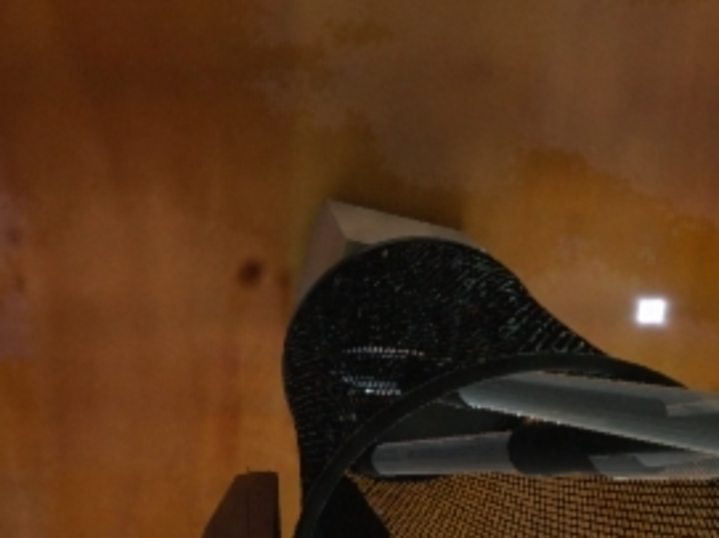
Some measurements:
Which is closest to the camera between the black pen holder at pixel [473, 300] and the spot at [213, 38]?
The black pen holder at pixel [473, 300] is nearer the lens.
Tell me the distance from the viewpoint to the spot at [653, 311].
The camera is 336 mm from the spot at [653, 311].
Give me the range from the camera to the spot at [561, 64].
It's 299 mm away.
